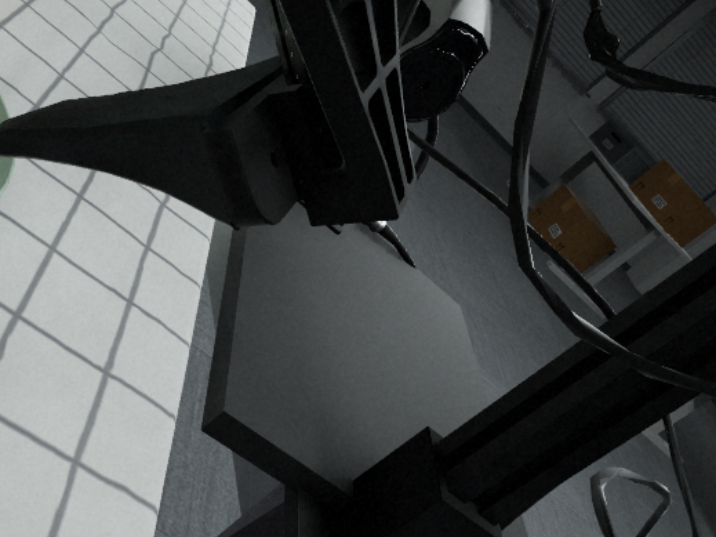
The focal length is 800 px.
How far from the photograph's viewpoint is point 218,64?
64.6cm

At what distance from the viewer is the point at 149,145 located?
0.152 metres

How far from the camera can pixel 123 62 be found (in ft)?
1.654

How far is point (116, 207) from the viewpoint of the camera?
38.3 cm

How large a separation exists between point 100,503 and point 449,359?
1.188 ft

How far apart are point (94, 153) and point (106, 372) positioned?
161 mm

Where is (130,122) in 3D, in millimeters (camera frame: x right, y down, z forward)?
(-44, -28, 152)

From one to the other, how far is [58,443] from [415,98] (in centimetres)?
34.4

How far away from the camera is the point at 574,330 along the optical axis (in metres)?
0.216

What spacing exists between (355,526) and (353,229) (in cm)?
29.9

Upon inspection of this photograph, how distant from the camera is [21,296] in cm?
29.4

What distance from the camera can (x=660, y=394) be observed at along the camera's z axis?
12.29 inches

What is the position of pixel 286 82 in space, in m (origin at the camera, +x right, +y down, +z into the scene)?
(-0.014, -0.037, 0.156)

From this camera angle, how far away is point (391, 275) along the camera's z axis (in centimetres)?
61.3

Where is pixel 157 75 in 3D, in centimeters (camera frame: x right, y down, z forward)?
(-13.6, -13.1, 53.4)

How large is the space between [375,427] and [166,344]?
14.0 cm

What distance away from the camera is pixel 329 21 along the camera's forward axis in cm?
12.9
